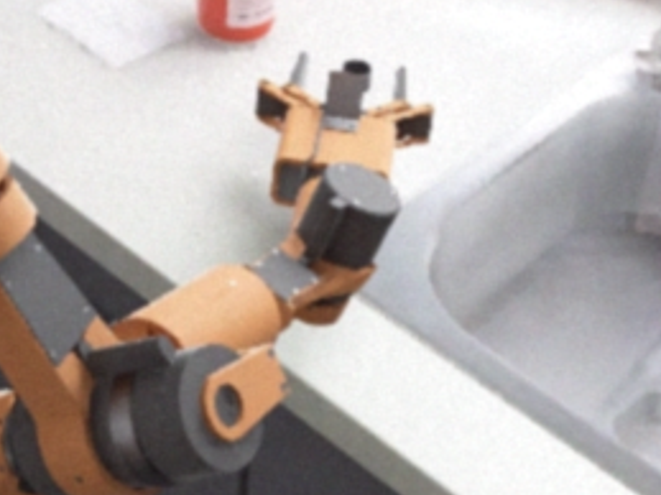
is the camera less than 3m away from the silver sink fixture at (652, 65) yes
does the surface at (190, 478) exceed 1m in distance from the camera no
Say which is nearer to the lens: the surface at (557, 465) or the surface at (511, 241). The closer one is the surface at (557, 465).
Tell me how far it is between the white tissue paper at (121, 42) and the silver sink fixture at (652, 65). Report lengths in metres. About 0.45m, straight-line.
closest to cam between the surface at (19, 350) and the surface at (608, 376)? The surface at (19, 350) is closest.
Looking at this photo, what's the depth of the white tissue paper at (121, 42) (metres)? Estimated at 1.43m.
